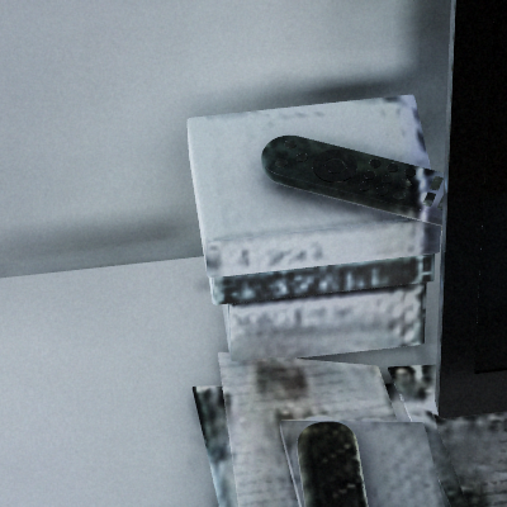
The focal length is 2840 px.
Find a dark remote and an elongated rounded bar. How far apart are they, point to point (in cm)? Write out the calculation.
Dark remote: pixel (372, 188), depth ≈ 183.2 cm
Elongated rounded bar: pixel (322, 442), depth ≈ 185.8 cm
Difference in the image plane ≈ 16.9 cm
Depth difference = 185.8 − 183.2 = 2.6 cm
Straight-line distance = √(difference in the image plane² + depth difference²) = √(16.9² + 2.6²) = 17.1 cm
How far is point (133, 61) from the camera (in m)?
1.892
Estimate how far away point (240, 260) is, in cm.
184.3
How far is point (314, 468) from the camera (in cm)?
184.4
